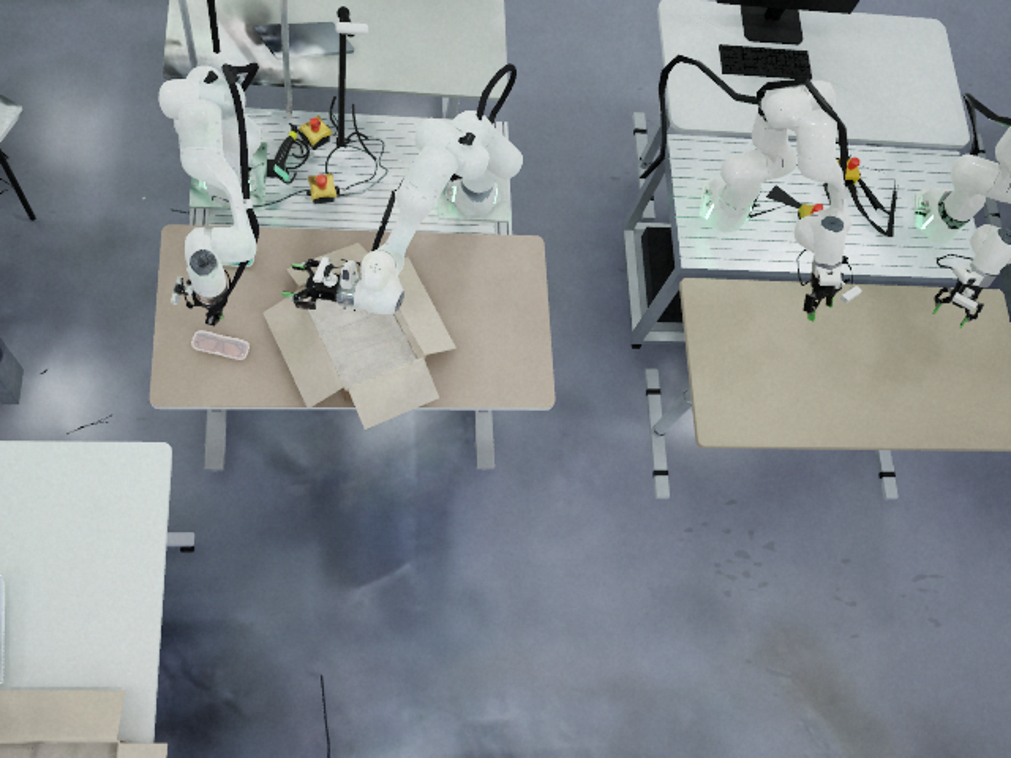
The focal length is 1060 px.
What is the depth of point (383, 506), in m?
3.96
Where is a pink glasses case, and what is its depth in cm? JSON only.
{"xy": [210, 338], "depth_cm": 311.1}
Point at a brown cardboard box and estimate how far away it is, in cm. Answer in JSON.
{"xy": [315, 381], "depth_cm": 308.6}
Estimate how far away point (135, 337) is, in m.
4.04
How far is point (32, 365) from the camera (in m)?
3.94
